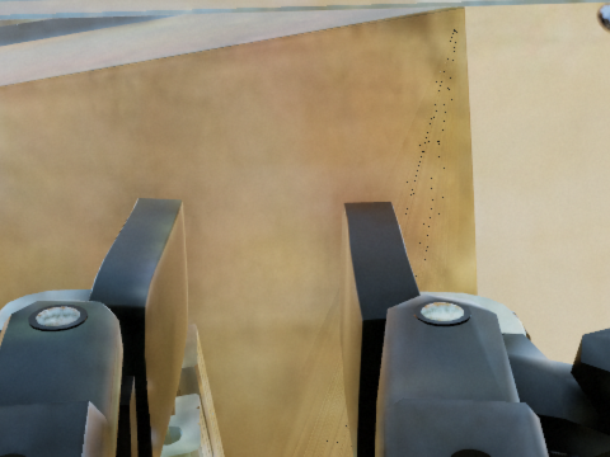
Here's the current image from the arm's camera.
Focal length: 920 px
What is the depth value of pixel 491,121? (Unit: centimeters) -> About 104.8 centimeters
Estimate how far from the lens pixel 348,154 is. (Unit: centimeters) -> About 16.1 centimeters
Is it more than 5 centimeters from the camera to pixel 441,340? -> Yes
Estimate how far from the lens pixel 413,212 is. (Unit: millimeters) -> About 168 millimeters
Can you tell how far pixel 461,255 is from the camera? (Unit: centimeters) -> About 17.3 centimeters
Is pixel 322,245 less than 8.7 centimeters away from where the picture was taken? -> No
